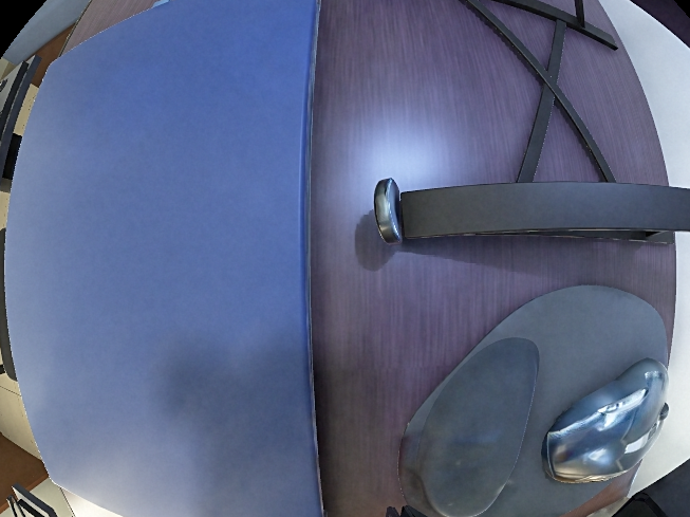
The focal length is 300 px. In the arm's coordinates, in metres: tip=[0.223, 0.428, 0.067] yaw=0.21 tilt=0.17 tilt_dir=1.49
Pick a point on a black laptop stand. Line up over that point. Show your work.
Black laptop stand: pixel (648, 204)
Spot straight below the gripper: (385, 451)
Offset right in the picture ≈ 0.106 m
Offset up in the picture ≈ 0.123 m
Picture right, in the arm's axes = (cos(yaw), sin(yaw)) = (cos(0.21), sin(0.21)) = (0.978, 0.208)
Picture up, in the arm's axes = (-sin(yaw), cos(yaw)) = (-0.208, 0.978)
Move = offset right × picture right + offset up × picture up = 0.106 × (0.978, 0.208) + 0.123 × (-0.208, 0.978) = (0.078, 0.142) m
Target = tip + move = (0.223, 0.428) + (0.078, 0.142) = (0.301, 0.570) m
Length of the move = √(0.078² + 0.142²) = 0.162 m
Already lined up (within 0.02 m)? 0.162 ≥ 0.02, so no
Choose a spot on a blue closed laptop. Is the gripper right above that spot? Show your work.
Blue closed laptop: pixel (131, 189)
Spot straight below the gripper: (385, 451)
Offset right in the picture ≈ -0.121 m
Offset up in the picture ≈ 0.132 m
Picture right, in the arm's axes = (cos(yaw), sin(yaw)) = (cos(0.21), sin(0.21)) = (0.978, 0.208)
Picture up, in the arm's axes = (-sin(yaw), cos(yaw)) = (-0.208, 0.978)
Move = offset right × picture right + offset up × picture up = -0.121 × (0.978, 0.208) + 0.132 × (-0.208, 0.978) = (-0.146, 0.104) m
Target = tip + move = (0.223, 0.428) + (-0.146, 0.104) = (0.077, 0.532) m
Length of the move = √((-0.146)² + 0.104²) = 0.179 m
Lined up (within 0.02 m)? 0.179 ≥ 0.02, so no
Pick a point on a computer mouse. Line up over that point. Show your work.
Computer mouse: pixel (633, 423)
Spot straight below the gripper: (385, 451)
Offset right in the picture ≈ 0.141 m
Offset up in the picture ≈ 0.009 m
Picture right, in the arm's axes = (cos(yaw), sin(yaw)) = (cos(0.21), sin(0.21)) = (0.978, 0.208)
Picture up, in the arm's axes = (-sin(yaw), cos(yaw)) = (-0.208, 0.978)
Move = offset right × picture right + offset up × picture up = 0.141 × (0.978, 0.208) + 0.009 × (-0.208, 0.978) = (0.136, 0.038) m
Target = tip + move = (0.223, 0.428) + (0.136, 0.038) = (0.359, 0.466) m
Length of the move = √(0.136² + 0.038²) = 0.141 m
Already lined up (within 0.02 m)? 0.141 ≥ 0.02, so no
